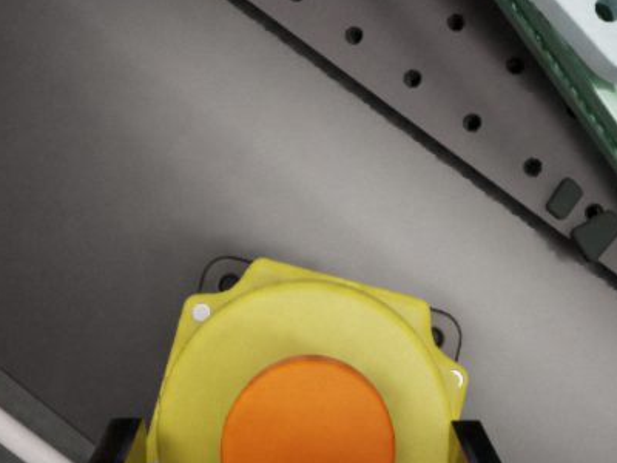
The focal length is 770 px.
Determine whether the yellow emergency stop button seen at [310, 442] is positioned at a distance of less than 40 centimetres from the camera. Write 1 for yes and 0 for no. 1
What's the 3D distance the surface at [216, 378] to the surface at [210, 162], in centimeters? Don't use digits. ten centimetres
Work out how far the surface at [57, 343] is from the camera's viewpoint. Measure in centimeters. Don't use digits. twenty-six centimetres
What's the distance from my viewpoint to the surface at [457, 445], in centimeters? Don't use digits. sixteen centimetres
which of the surface at [321, 34] and the surface at [307, 280] does the camera see from farther away the surface at [321, 34]
